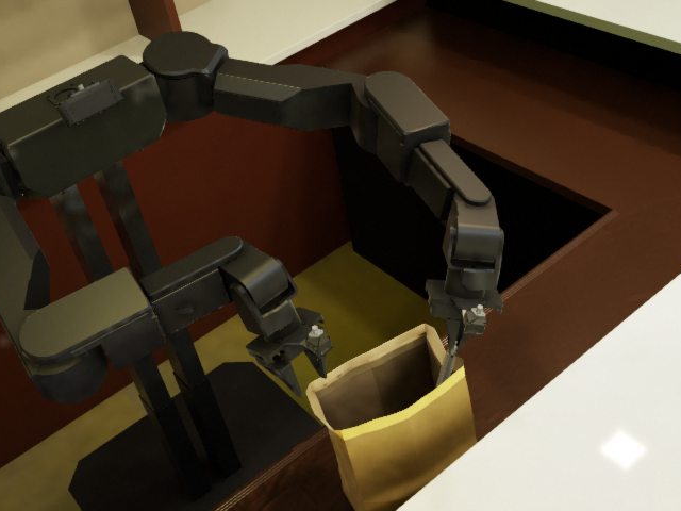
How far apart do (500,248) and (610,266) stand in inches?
27.10

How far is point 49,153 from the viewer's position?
4.187 ft

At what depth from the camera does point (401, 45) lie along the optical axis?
8.544 feet

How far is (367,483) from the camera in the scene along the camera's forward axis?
126.3 centimetres

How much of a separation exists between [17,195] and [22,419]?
145.4cm

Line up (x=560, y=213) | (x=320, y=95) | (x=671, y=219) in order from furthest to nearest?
(x=560, y=213)
(x=671, y=219)
(x=320, y=95)

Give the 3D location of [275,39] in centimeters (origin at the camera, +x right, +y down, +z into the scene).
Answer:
(-20.4, -67.0, 258.0)

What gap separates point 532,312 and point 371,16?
1.412 meters

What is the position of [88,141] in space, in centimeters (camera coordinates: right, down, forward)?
(-40.0, -18.2, 131.0)

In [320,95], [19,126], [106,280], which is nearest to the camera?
[106,280]

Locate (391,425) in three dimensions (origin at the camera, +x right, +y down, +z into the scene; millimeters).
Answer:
(73, 246, 1209)

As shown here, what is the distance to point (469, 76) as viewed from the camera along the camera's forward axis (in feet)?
7.874

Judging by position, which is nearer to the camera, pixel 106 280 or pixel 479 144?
pixel 106 280

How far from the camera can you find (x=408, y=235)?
2.729 m

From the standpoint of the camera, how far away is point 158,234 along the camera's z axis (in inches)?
100.78

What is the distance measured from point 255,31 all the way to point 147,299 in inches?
69.25

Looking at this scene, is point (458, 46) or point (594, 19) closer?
point (594, 19)

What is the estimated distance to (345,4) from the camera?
106.03 inches

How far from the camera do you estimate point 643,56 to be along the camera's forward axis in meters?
2.214

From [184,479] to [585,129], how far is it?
132.6 cm

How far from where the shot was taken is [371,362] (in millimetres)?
1314

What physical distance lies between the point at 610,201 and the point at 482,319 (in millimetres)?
926

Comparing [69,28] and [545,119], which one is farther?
[69,28]
